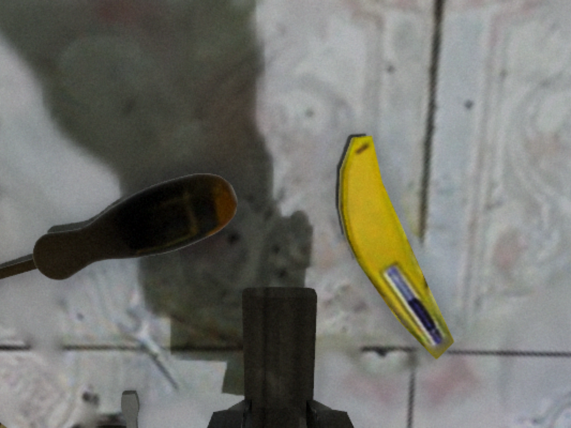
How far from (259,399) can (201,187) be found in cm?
10.0

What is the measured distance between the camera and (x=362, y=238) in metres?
0.212

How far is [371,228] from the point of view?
211 mm

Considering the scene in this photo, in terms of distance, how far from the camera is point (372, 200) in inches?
8.19

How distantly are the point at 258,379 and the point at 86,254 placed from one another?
0.362 feet

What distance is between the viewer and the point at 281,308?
15.5 cm

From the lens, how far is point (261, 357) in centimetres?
16.0

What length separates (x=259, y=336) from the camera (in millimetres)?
158

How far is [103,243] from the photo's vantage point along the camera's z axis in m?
0.193

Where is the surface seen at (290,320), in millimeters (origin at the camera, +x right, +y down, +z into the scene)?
(2, 43, 157)

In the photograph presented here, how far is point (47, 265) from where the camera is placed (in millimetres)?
196

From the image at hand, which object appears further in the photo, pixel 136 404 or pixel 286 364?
pixel 136 404

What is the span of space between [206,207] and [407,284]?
11.9 centimetres

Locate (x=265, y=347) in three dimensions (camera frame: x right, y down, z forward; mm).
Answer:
(-8, 55, 159)

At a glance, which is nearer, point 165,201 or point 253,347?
point 253,347

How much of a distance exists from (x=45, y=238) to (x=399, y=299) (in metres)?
0.194

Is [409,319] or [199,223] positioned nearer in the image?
[199,223]
